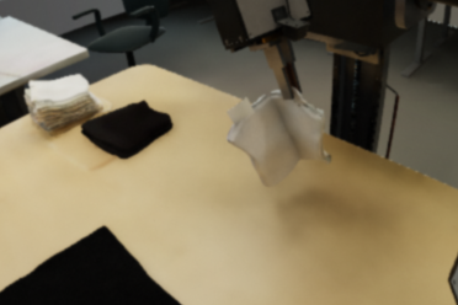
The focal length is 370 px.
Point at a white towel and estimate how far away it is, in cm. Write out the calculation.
Pixel: (278, 148)
Edges: (241, 149), (324, 116)
Size in the image = sqrt((324 - 241)^2 + (149 - 116)^2) = 89 px
Real size ≈ 12.9 cm
Distance from the camera = focal length * real size / size in the image = 370 * 12.9 / 89 = 53.6 cm
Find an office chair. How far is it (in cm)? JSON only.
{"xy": [142, 10], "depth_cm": 215.6}
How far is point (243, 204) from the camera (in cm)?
62.3
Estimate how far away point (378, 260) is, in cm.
48.8
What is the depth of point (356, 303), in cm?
43.5
